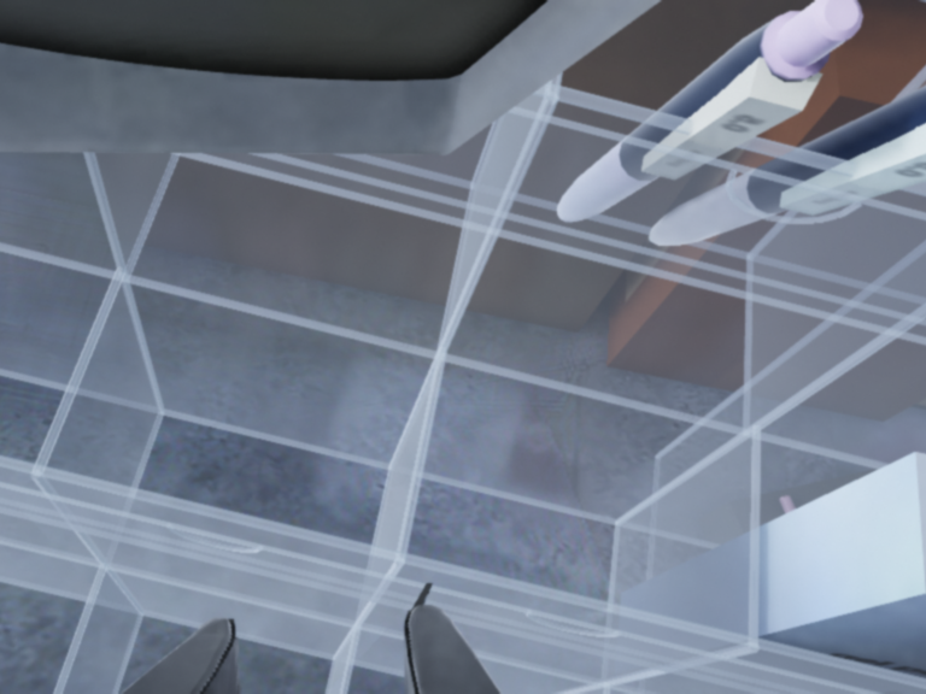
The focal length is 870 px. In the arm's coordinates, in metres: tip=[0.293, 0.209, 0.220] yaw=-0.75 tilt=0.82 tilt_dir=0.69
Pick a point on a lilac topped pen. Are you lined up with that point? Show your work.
Lilac topped pen: pixel (756, 87)
Where the gripper would land, going straight down: below the picture
Offset right in the picture: about 0.053 m
Offset up in the picture: about 0.070 m
Picture right, in the arm's axes = (cos(yaw), sin(yaw)) = (cos(-0.75), sin(-0.75)) = (0.732, -0.682)
Picture up, in the arm's axes = (-sin(yaw), cos(yaw)) = (0.682, 0.732)
Move = offset right * picture right + offset up * picture up = 0.053 * (0.732, -0.682) + 0.070 * (0.682, 0.732) = (0.087, 0.015) m
Goal = tip + move = (0.293, 0.209) + (0.087, 0.015) = (0.380, 0.224) m
Distance to move = sqrt(0.087^2 + 0.015^2) = 0.088 m
Lined up (within 0.02 m)? 0.088 >= 0.02, so no
